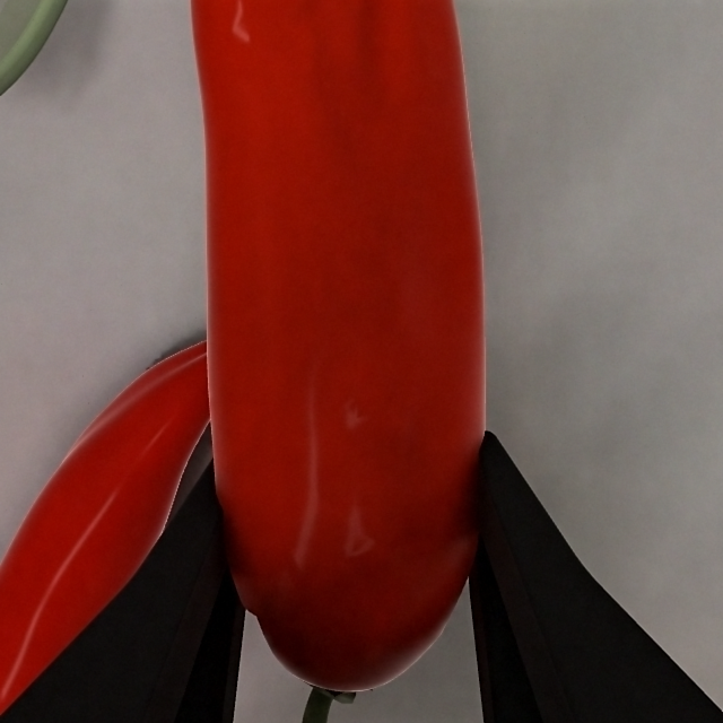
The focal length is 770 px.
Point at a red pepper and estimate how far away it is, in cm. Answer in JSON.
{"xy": [334, 463], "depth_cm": 9.5}
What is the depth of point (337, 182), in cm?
9.6
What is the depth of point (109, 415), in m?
0.168
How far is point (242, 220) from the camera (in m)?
0.096
